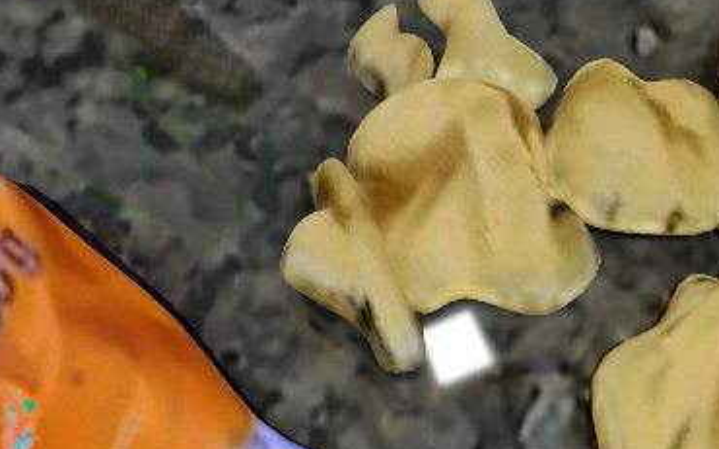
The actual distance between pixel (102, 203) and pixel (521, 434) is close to 9.3 cm.
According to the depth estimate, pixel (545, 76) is 15.4 cm from the camera.
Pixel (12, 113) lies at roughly 17.3 cm from the camera.
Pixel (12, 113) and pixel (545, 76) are 10.9 cm apart.
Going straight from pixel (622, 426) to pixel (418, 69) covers 7.4 cm.
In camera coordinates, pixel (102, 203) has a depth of 16.8 cm.
